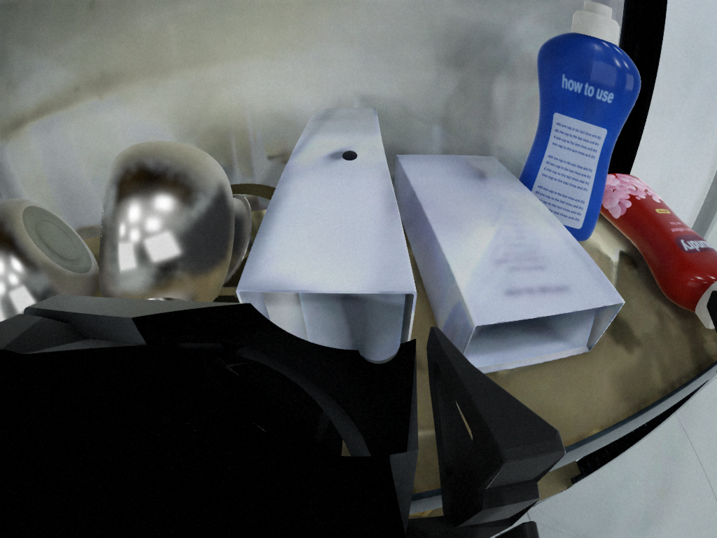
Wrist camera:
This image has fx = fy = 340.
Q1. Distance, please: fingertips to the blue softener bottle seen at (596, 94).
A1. around 279 millimetres

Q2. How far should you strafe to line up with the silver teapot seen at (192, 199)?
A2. left 81 millimetres

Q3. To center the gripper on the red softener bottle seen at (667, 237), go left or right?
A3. right

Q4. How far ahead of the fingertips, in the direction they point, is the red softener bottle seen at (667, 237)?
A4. around 100 millimetres

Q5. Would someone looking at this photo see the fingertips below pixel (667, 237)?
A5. yes

